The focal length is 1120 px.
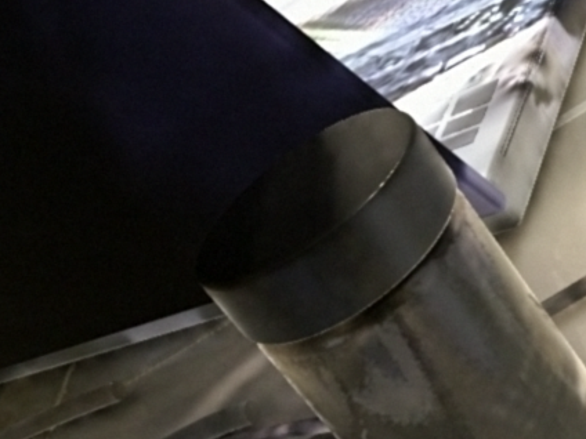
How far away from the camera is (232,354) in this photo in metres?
0.383

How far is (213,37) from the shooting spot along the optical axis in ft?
0.894

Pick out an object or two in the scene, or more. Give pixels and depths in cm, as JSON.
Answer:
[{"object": "cord", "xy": [42, 424], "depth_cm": 42.3}]

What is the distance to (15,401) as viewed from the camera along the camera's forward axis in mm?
480

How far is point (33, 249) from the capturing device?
0.380 metres

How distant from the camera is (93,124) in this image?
0.311 metres

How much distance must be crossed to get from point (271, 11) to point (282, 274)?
11.0 centimetres

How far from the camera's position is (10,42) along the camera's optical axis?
28.3cm

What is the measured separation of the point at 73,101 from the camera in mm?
302

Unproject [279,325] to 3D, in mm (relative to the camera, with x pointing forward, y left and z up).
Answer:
(181, 2, -17)

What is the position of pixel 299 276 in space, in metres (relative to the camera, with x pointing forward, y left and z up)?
(0.174, -0.001, -0.009)

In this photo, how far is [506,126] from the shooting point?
34.4 centimetres
